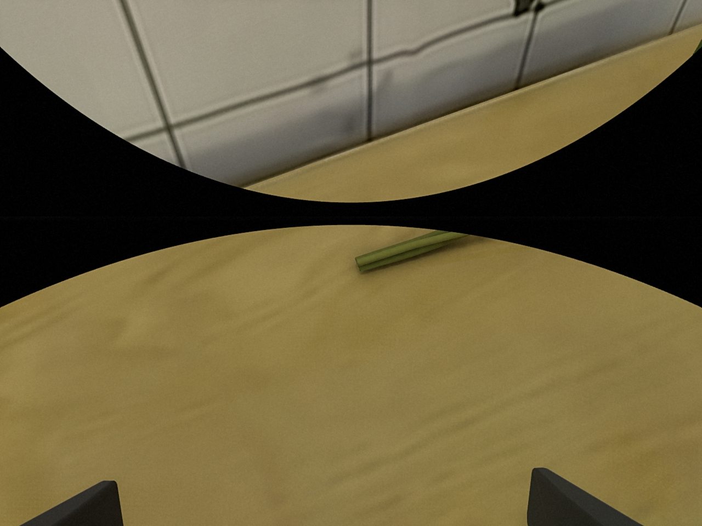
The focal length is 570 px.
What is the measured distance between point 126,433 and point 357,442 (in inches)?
3.72

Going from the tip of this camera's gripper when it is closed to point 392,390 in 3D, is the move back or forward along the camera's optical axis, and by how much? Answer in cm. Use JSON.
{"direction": "forward", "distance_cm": 11.9}

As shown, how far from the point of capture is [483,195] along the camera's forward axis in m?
0.018

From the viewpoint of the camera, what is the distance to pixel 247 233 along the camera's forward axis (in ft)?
0.974

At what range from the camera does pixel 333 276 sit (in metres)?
0.279

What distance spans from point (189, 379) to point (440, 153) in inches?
7.33

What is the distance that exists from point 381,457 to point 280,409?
4.6 cm

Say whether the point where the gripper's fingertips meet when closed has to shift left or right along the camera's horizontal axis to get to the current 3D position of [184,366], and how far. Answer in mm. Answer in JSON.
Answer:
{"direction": "left", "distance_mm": 67}

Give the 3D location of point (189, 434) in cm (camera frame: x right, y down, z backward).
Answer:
(-6.6, 7.0, -23.3)

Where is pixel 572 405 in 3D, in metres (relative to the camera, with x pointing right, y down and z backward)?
(0.092, 0.059, -0.238)

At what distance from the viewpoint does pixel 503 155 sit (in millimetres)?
329

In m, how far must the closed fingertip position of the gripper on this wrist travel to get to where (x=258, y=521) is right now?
0.104

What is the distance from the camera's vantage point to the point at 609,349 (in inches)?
9.97

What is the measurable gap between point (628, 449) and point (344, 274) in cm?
14.2

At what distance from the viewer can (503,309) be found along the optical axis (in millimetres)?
267

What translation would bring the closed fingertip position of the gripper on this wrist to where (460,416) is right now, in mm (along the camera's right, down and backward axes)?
(51, 12, -112)

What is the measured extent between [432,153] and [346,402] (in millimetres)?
159

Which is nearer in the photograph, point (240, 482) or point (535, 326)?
point (240, 482)

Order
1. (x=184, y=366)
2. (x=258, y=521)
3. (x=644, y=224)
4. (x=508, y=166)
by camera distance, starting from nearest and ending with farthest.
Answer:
(x=644, y=224) < (x=258, y=521) < (x=184, y=366) < (x=508, y=166)

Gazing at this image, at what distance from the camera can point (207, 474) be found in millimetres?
223

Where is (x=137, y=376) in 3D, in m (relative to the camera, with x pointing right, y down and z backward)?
(-0.092, 0.049, -0.249)

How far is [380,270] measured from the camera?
0.923 feet

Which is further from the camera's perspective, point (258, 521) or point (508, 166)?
point (508, 166)

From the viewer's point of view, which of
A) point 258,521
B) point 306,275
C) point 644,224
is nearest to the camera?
point 644,224

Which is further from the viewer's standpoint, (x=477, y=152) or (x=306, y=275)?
(x=477, y=152)

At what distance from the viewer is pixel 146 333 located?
0.262 metres

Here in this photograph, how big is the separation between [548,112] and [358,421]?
228 mm
